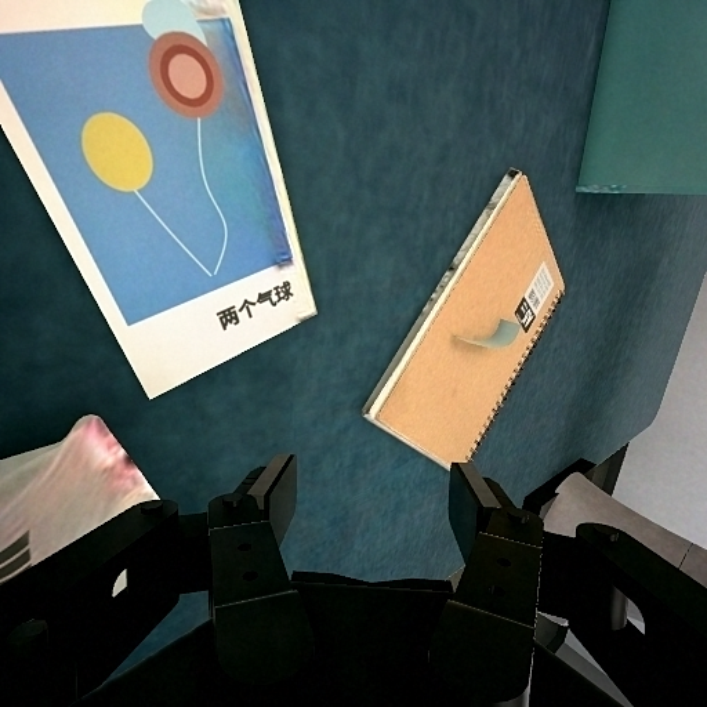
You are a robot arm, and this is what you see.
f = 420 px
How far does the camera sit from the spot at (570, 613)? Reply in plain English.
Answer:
Relative to the camera, the spot at (570, 613) sits at a depth of 9.5cm.
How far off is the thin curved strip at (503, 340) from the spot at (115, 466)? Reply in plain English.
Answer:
The estimated distance from the thin curved strip at (503, 340) to the spot at (115, 466) is 28.3cm.
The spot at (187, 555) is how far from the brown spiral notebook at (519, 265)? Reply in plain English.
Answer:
Straight-line distance, the brown spiral notebook at (519, 265) to the spot at (187, 555): 32.5cm.
